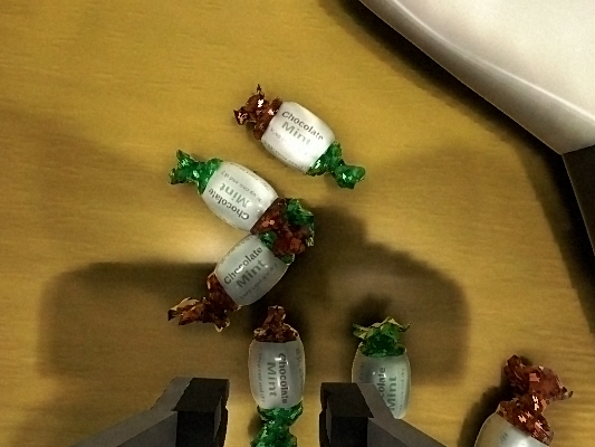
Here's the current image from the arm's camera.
### Estimate depth: the wrapped mint located at [284, 402].
A: 5.7 in
B: 9.4 in
C: 3.5 in
C

### Which has more distance from the camera: the point at [337, 401] or the point at [507, 65]?
A: the point at [337, 401]
B: the point at [507, 65]
B

### How far is the point at [459, 45] from where the picture was taken?
A: 2.1 in
B: 3.5 in
B

